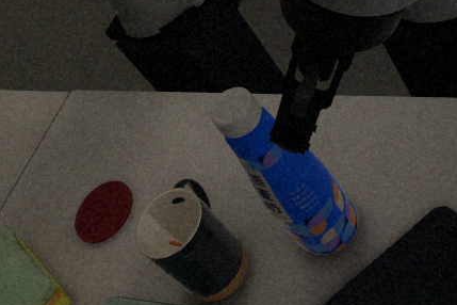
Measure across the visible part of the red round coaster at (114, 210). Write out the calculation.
Physical size ≈ 9.0 cm
Endpoints: (78, 237), (128, 187)
Apparent size = √((128 − 78)² + (237 − 187)²) = 71 px
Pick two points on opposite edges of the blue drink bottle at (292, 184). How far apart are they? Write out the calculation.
Physical size ≈ 6.6 cm
Endpoints: (265, 206), (322, 162)
Apparent size = √((322 − 265)² + (206 − 162)²) = 72 px
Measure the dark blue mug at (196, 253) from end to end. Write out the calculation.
Physical size ≈ 12.5 cm
Endpoints: (155, 197), (227, 296)
Apparent size = √((227 − 155)² + (296 − 197)²) = 122 px
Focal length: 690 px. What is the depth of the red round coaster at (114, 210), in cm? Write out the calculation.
Depth = focal length × physical size / apparent size = 690 × 9.0 / 71 = 87.5 cm
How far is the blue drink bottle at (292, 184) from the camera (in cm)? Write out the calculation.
Depth = focal length × physical size / apparent size = 690 × 6.6 / 72 = 63.2 cm
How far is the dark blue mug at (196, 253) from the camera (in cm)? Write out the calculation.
Depth = focal length × physical size / apparent size = 690 × 12.5 / 122 = 70.7 cm
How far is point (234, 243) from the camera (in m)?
0.712
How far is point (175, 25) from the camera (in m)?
1.056
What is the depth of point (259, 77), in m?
1.217
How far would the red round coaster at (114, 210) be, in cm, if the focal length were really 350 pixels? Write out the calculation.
Depth = focal length × physical size / apparent size = 350 × 9.0 / 71 = 44.4 cm
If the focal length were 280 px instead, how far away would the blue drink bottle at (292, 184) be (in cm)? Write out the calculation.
Depth = focal length × physical size / apparent size = 280 × 6.6 / 72 = 25.7 cm
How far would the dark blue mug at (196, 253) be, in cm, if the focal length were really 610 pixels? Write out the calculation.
Depth = focal length × physical size / apparent size = 610 × 12.5 / 122 = 62.5 cm
